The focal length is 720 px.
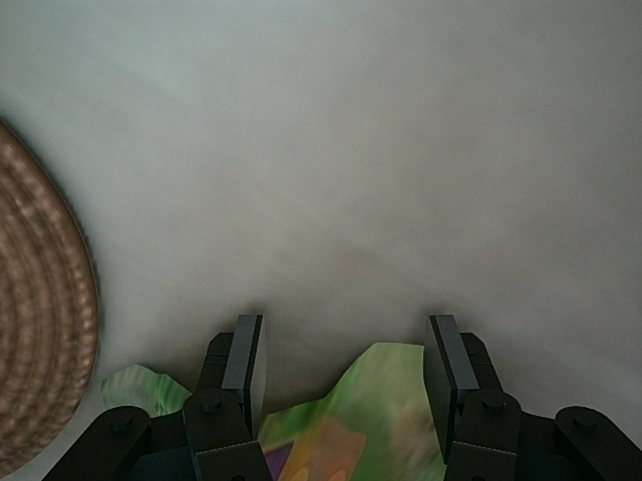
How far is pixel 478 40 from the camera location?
17.5cm

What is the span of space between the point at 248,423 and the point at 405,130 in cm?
8.2

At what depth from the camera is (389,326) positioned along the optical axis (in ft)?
0.691

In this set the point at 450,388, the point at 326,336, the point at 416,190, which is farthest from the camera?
the point at 326,336

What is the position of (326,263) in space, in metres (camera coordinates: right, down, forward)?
(0.002, 0.006, 0.202)

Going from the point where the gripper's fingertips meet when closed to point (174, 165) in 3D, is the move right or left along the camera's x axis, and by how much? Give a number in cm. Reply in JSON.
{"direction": "left", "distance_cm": 4.5}

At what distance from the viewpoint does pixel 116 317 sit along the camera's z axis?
0.691 ft

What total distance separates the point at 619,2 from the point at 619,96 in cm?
2.3

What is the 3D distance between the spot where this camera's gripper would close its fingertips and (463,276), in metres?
0.040

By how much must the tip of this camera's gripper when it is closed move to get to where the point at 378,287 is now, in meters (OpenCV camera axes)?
(0.010, -0.017, 0.006)

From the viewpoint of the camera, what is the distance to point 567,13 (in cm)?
17.2

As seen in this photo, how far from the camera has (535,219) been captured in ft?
0.641

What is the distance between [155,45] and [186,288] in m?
0.068

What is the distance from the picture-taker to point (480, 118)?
0.601 feet

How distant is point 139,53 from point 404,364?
0.113 m

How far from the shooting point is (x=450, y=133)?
185 millimetres

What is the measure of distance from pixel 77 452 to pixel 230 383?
37 millimetres

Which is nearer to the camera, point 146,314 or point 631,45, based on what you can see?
point 631,45

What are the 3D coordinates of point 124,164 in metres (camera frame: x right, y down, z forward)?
(-0.052, -0.020, 0.190)

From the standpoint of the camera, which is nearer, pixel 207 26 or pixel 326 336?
pixel 207 26

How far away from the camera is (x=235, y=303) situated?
208mm

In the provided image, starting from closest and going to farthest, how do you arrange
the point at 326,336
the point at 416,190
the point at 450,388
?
the point at 450,388 < the point at 416,190 < the point at 326,336

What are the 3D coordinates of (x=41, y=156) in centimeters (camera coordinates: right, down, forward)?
(-7.3, -2.2, 18.9)

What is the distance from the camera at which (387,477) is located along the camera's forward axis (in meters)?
0.210

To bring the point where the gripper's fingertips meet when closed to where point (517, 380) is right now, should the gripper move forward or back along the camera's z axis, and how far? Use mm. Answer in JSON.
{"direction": "forward", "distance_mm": 20}

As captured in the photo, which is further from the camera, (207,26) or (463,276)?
(463,276)

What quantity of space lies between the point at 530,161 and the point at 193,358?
0.112m
